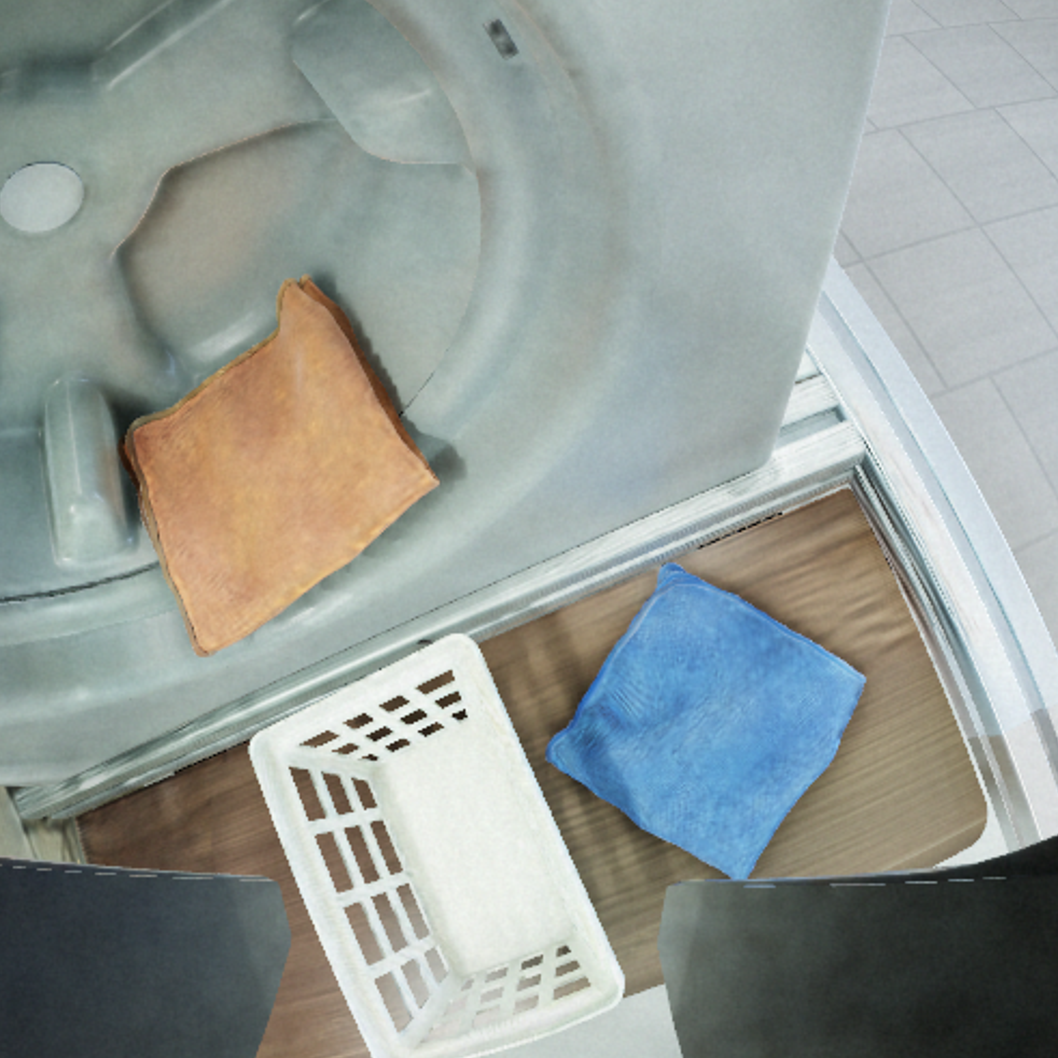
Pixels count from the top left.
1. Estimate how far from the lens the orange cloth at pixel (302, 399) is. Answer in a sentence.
Its depth is about 9.2 in.
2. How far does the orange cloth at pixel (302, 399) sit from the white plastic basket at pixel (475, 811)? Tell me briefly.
About 7.3 in, straight-line.
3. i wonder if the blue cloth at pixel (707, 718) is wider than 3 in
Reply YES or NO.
YES.
